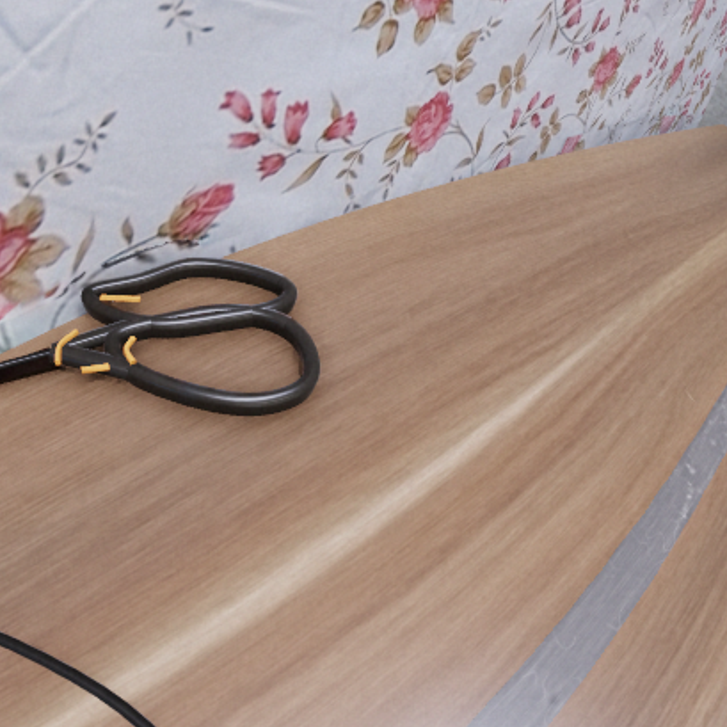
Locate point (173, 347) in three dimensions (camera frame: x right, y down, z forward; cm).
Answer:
(-9.1, -0.9, 27.2)

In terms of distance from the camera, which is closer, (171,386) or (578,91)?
(171,386)

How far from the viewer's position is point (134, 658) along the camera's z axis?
174 mm

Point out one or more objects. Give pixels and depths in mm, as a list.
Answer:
- black scissors (194, 319): 272 mm

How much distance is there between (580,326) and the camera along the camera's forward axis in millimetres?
354

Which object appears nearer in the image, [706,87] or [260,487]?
[260,487]

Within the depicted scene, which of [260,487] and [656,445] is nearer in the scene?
[260,487]

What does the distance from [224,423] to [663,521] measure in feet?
0.729

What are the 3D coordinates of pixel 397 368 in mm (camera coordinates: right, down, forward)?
(17, 3, 293)

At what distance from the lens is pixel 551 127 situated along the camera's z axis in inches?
21.06

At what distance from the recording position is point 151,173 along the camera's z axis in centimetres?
25.9

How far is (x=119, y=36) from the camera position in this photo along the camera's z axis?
0.197 metres

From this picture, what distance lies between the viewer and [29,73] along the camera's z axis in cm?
18.0

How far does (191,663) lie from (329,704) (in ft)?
0.168

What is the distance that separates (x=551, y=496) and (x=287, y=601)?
0.439 ft

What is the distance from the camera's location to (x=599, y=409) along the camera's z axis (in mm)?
308

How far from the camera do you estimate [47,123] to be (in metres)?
0.201

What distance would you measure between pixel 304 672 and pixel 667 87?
2.936 ft
